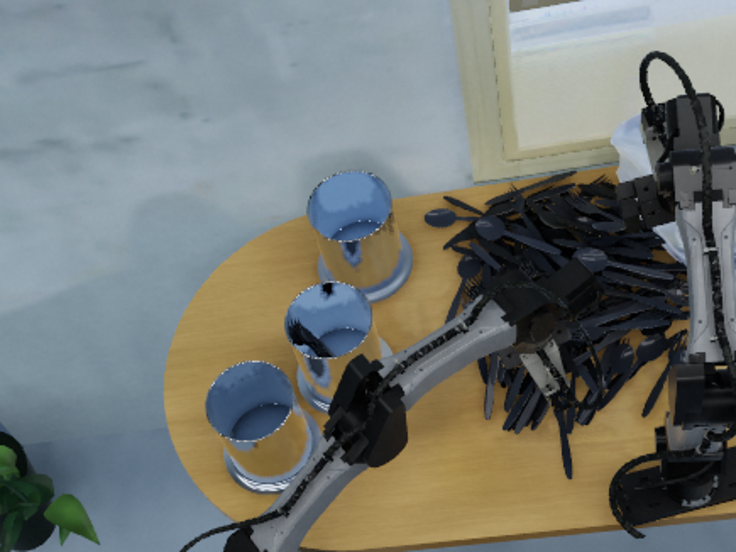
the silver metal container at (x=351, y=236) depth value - 2.21 m
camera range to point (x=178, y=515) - 2.84 m
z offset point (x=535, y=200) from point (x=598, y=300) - 0.39 m
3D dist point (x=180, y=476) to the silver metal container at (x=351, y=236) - 0.92 m
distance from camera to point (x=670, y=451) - 1.79 m
